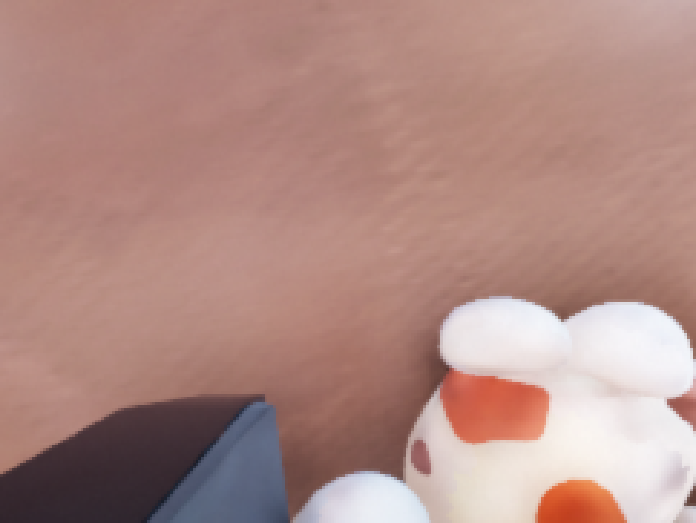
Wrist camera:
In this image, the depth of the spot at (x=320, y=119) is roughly 3.5 inches.
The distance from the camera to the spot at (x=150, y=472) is 2.1 inches.
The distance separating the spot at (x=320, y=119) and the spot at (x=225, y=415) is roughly 1.6 inches.
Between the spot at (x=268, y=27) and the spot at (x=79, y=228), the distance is 1.4 inches.
